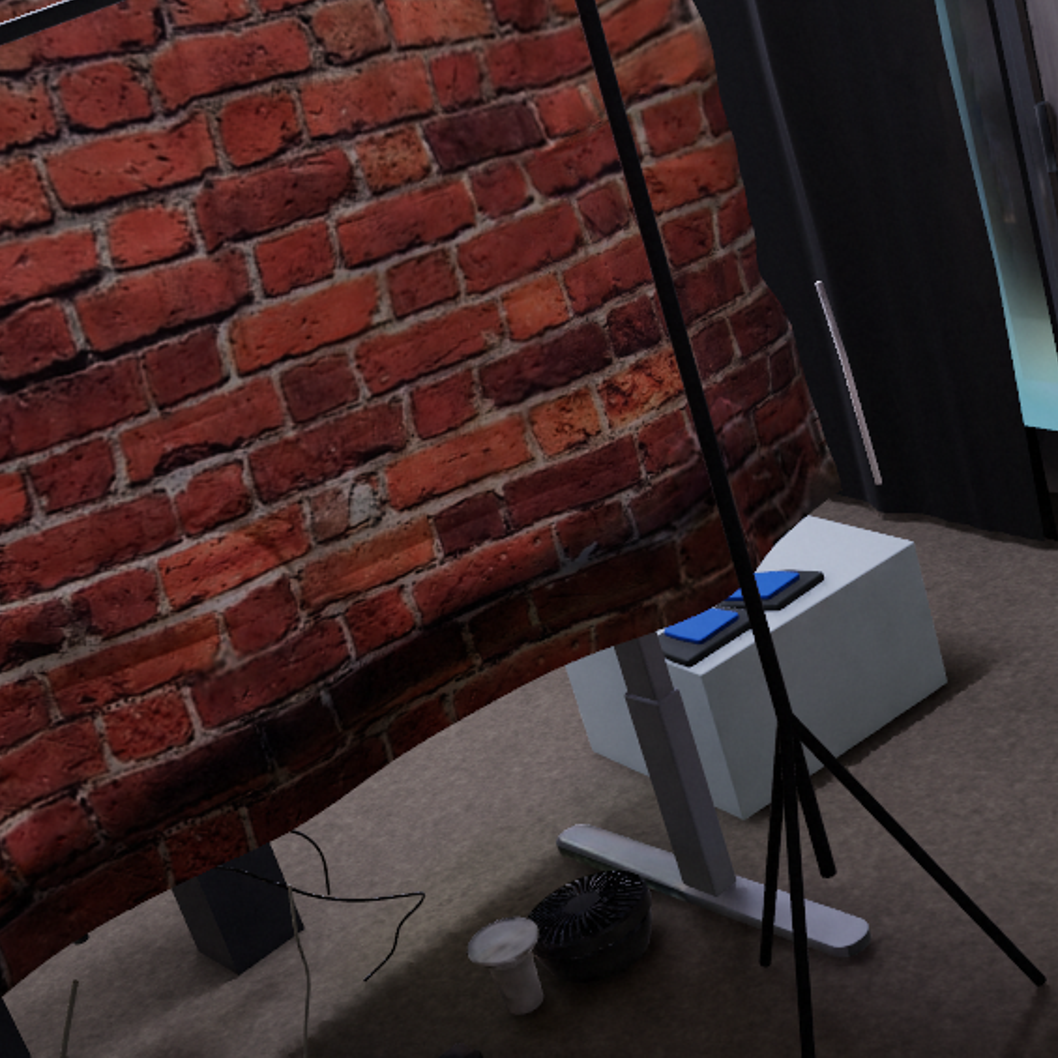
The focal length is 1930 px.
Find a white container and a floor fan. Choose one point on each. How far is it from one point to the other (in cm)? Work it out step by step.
White container: pixel (519, 995), depth ≈ 291.2 cm
Floor fan: pixel (577, 940), depth ≈ 290.8 cm
Difference across the image ≈ 12.1 cm
Depth difference = 291.2 - 290.8 = 0.4 cm
Straight-line distance = √(difference across the image² + depth difference²) = √(12.1² + 0.4²) = 12.1 cm
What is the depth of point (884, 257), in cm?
378.6
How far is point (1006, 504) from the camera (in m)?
3.823
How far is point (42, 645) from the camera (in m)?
1.925
